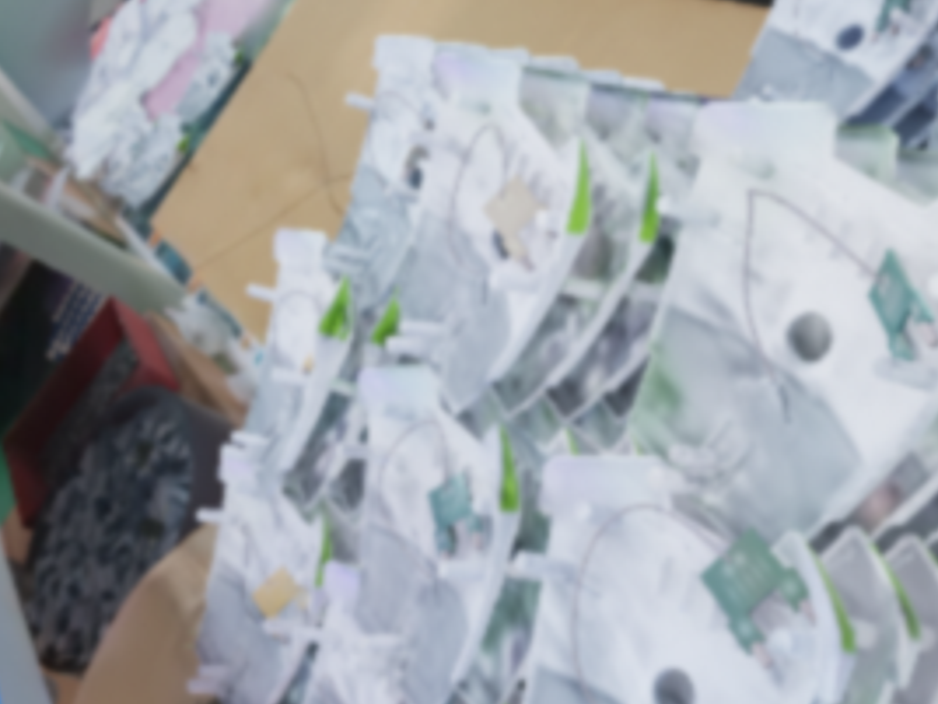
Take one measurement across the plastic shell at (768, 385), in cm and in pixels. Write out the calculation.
Actual size: about 10.1 cm
Edges: (703, 514), (874, 179)
Size in the image = sqrt((874 - 703)^2 + (514 - 179)^2) = 376 px
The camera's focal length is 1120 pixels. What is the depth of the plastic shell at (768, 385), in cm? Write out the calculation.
Depth = focal length * actual size / size in the image = 1120 * 10.1 / 376 = 30.1 cm
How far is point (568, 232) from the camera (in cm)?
32.0
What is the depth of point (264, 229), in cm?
105.3
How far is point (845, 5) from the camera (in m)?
0.548
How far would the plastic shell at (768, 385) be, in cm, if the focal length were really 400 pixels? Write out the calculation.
Depth = focal length * actual size / size in the image = 400 * 10.1 / 376 = 10.7 cm
